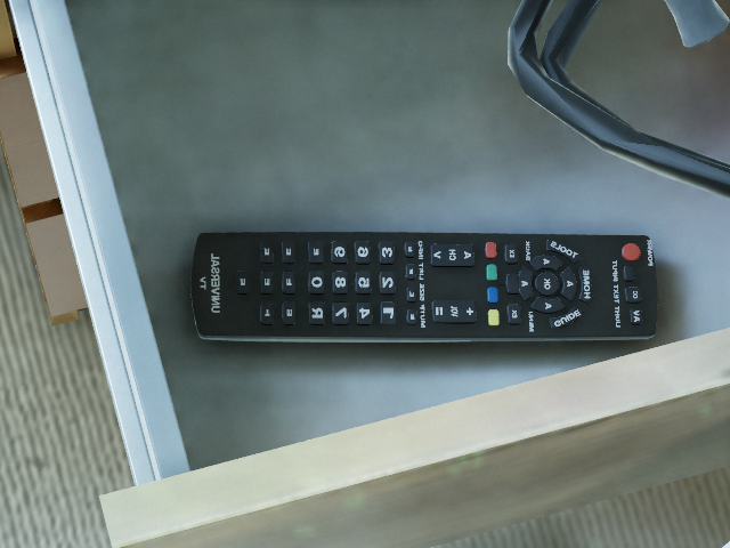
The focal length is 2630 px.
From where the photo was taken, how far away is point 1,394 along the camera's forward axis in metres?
1.706

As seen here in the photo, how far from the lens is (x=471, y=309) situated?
1169 millimetres

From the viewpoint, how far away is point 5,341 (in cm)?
171.6

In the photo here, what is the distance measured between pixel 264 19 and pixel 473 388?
20.1 centimetres

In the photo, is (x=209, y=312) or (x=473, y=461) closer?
(x=473, y=461)

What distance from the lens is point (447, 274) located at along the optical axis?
1.174m

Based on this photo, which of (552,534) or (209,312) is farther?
(552,534)

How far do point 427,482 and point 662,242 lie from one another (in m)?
0.240

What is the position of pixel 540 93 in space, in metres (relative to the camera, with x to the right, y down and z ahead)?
(0.030, -0.031, 0.457)

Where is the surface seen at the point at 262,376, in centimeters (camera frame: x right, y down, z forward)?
(-4.6, 4.6, 118.1)

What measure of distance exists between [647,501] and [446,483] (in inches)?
27.22

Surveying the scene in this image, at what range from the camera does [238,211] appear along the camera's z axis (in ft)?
3.945

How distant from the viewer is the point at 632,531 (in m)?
1.697

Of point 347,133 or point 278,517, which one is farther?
point 347,133

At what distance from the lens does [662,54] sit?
1233 millimetres

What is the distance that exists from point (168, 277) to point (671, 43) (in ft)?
0.857

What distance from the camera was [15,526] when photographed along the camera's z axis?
5.517ft
